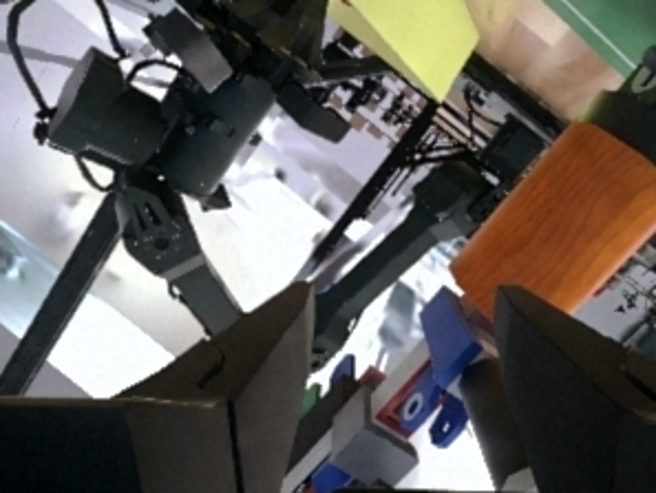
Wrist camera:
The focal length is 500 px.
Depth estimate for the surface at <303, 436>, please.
About 27.1 cm
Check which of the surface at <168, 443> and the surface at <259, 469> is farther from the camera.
The surface at <259, 469>
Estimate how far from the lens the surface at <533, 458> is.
About 8.5 cm
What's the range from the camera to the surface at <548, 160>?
About 17.6 cm
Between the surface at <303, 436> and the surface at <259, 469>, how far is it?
About 20.9 cm
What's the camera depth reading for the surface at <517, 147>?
About 54.3 cm
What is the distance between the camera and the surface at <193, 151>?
About 40.4 cm
